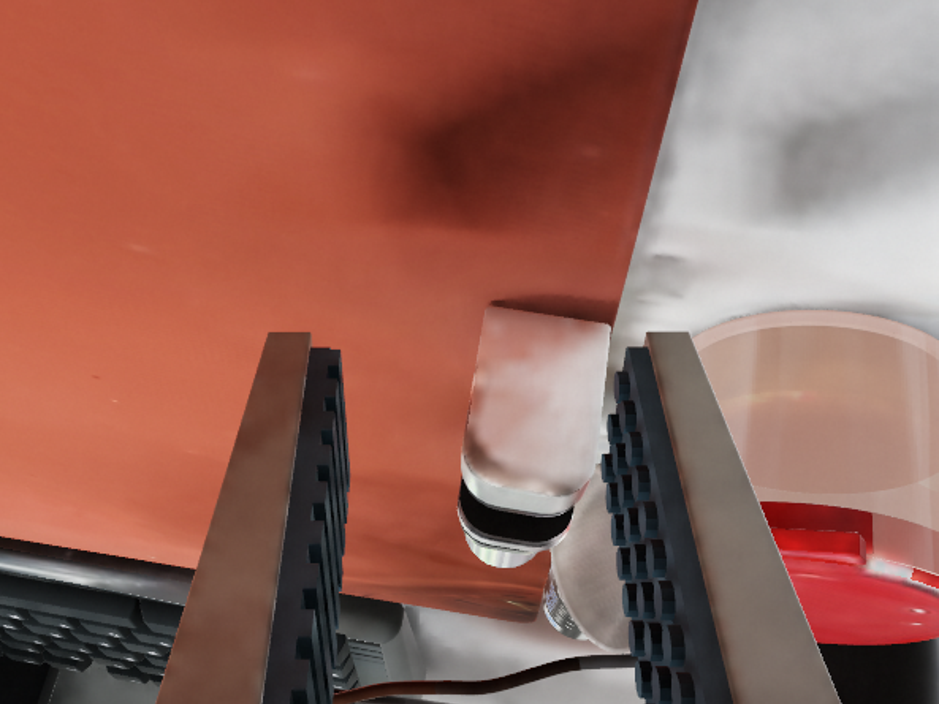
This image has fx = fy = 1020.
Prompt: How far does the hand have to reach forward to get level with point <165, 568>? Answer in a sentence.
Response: The axial distance from the jaws to point <165, 568> is 0.13 m.

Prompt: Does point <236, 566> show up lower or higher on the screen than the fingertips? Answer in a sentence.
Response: In the 2D image, point <236, 566> appears lower than the fingertips.

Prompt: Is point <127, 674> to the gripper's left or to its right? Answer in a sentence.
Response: Relative to my fingers, point <127, 674> is on my left.

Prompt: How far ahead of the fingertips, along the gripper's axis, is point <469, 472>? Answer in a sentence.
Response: Only counting the approach direction, point <469, 472> is forward of the fingertip plane by 0.01 m.

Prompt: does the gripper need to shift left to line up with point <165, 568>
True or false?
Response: true

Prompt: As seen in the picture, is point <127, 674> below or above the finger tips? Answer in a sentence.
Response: In the picture, point <127, 674> is below the finger tips.

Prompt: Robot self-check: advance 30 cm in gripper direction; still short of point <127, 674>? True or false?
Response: false

